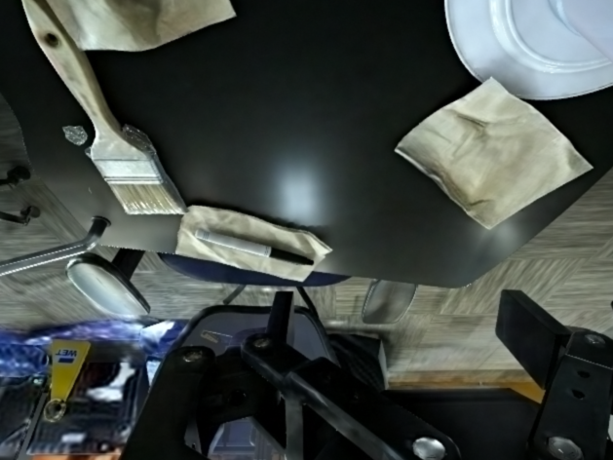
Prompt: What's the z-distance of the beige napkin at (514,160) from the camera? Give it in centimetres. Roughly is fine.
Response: 33 centimetres, roughly.

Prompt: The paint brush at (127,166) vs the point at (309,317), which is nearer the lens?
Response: That's the paint brush at (127,166).

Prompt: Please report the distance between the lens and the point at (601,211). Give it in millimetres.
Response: Around 1480 millimetres.

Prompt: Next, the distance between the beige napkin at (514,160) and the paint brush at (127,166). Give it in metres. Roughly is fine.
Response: I get 0.34 metres.

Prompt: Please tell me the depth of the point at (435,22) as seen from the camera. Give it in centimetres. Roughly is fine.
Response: Depth: 25 centimetres.

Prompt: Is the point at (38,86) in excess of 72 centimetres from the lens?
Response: No.

